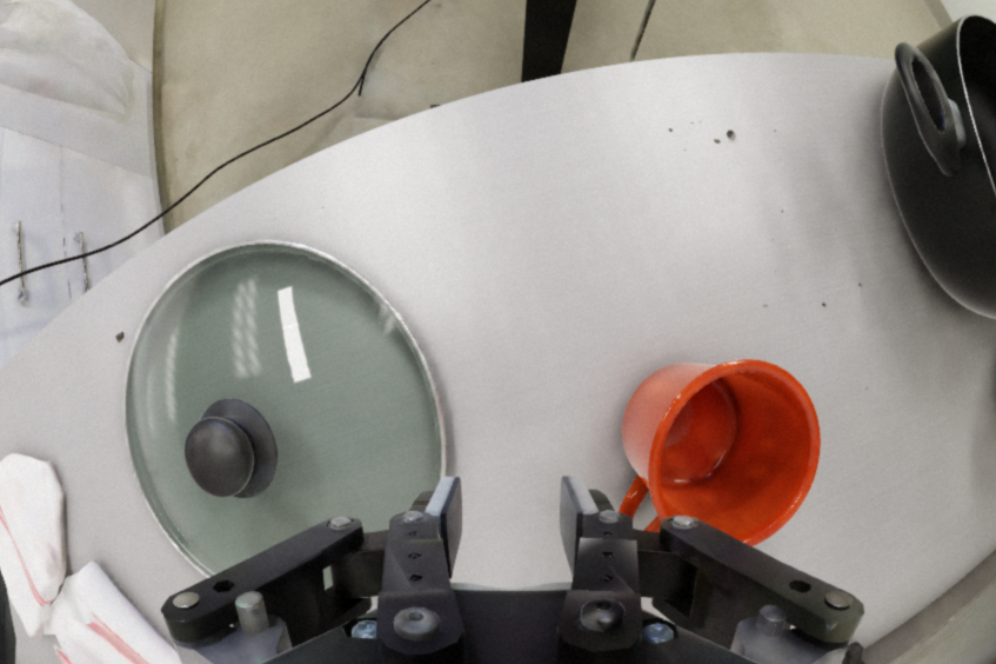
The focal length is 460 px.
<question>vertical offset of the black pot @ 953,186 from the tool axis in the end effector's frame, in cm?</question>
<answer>up 16.6</answer>
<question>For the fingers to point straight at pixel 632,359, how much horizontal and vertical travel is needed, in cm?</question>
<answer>right 7.0, up 4.3</answer>
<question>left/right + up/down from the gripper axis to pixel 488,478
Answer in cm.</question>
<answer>left 1.4, down 2.8</answer>
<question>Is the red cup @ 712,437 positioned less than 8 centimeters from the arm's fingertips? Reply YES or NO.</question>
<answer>NO</answer>
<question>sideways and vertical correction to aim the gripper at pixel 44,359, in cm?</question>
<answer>left 41.7, up 5.4</answer>
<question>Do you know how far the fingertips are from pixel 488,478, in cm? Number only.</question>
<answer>11.1</answer>
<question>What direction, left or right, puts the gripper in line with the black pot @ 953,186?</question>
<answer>right</answer>
